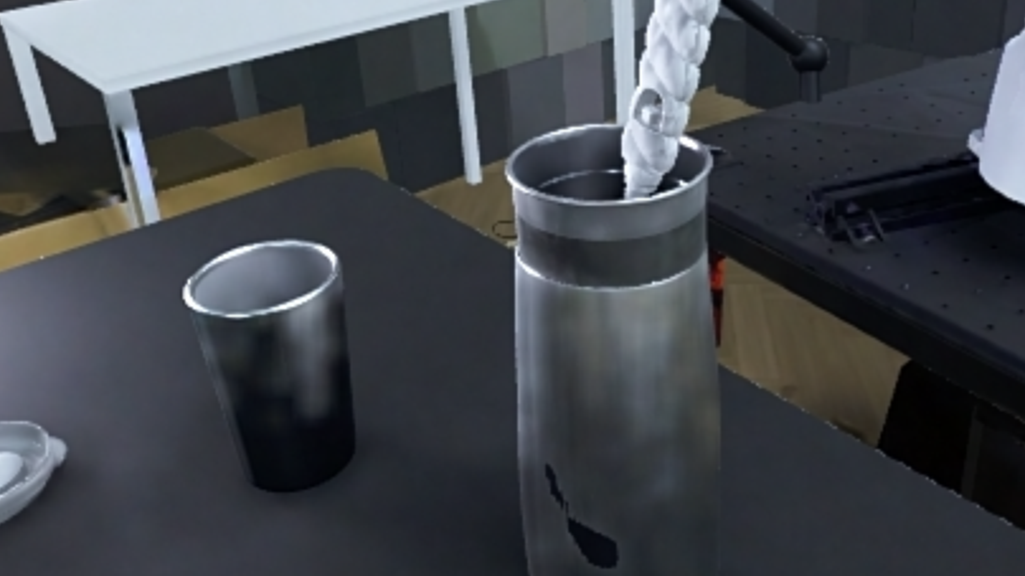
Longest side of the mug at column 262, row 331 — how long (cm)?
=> 14.3 centimetres
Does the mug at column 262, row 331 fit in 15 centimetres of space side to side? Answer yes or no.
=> yes
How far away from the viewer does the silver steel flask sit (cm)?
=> 36.0 centimetres
